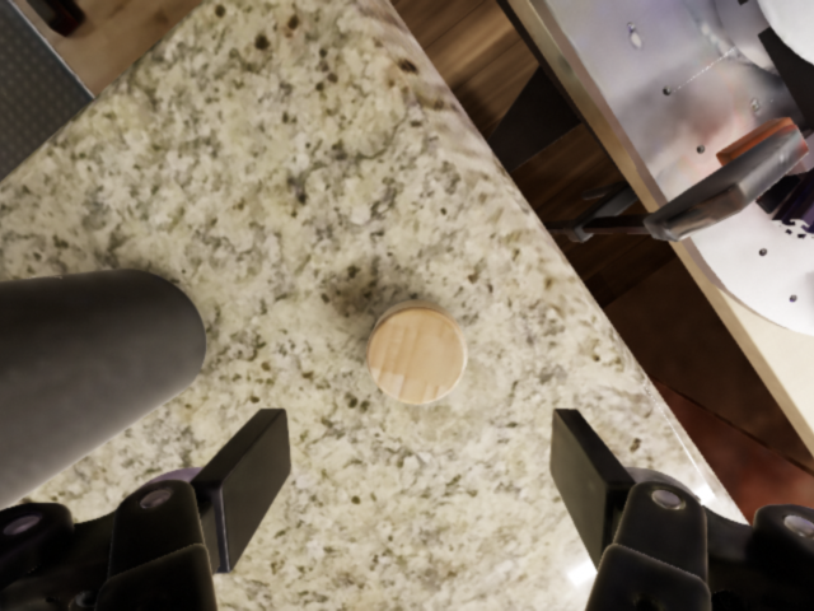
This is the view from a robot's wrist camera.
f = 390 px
gripper-frame offset to the surface at (280, 595)?
1. left by 87 millimetres, up by 154 millimetres, forward by 82 millimetres
2. left by 87 millimetres, down by 154 millimetres, forward by 82 millimetres
3. right by 87 millimetres, up by 154 millimetres, forward by 82 millimetres
4. right by 87 millimetres, down by 154 millimetres, forward by 82 millimetres
Answer: 2. left by 87 millimetres, down by 154 millimetres, forward by 82 millimetres
gripper-frame offset to the surface at (401, 567)?
1. left by 14 millimetres, up by 137 millimetres, forward by 85 millimetres
2. left by 14 millimetres, down by 137 millimetres, forward by 85 millimetres
Answer: 2. left by 14 millimetres, down by 137 millimetres, forward by 85 millimetres
